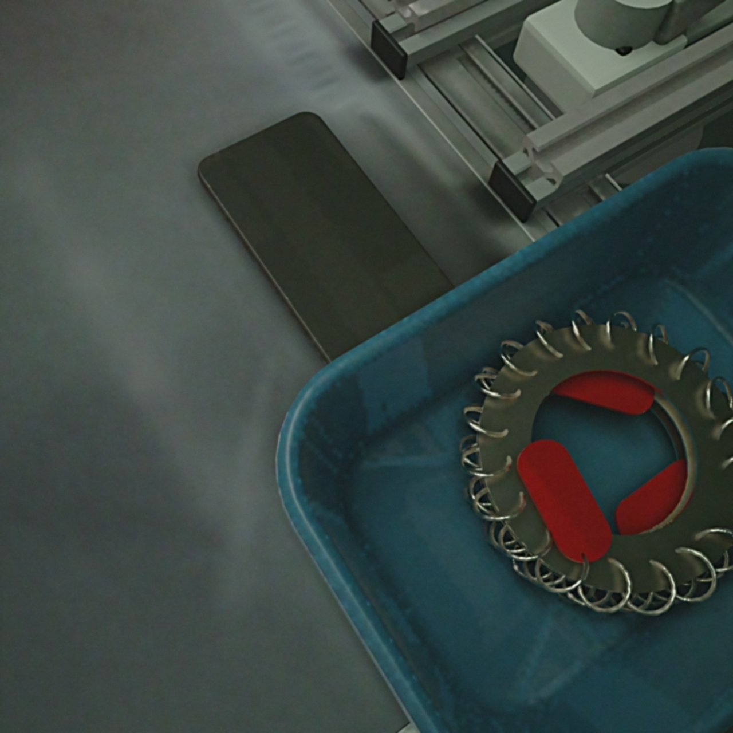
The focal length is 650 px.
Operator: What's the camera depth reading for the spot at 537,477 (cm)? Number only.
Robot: 25.4
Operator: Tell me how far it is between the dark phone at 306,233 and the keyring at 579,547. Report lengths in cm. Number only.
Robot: 18.9
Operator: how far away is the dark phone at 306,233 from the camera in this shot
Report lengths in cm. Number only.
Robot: 32.0
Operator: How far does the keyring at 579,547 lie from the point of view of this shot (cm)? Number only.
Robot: 24.5
